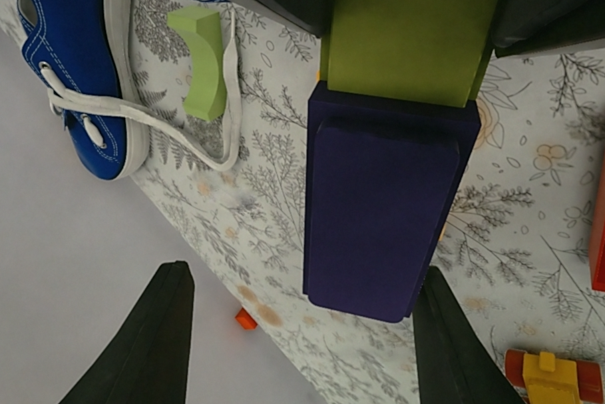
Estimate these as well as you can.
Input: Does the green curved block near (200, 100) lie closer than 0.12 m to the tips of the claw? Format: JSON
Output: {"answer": false}
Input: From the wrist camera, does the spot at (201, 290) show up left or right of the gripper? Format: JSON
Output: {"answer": "left"}
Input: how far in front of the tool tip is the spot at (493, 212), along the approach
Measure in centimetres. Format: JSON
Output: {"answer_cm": 10.5}
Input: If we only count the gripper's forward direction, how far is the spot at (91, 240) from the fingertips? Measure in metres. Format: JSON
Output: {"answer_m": 0.221}
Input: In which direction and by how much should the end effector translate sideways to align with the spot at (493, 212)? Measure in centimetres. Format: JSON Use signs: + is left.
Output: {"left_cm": -12.1}
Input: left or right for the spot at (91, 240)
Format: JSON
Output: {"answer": "left"}
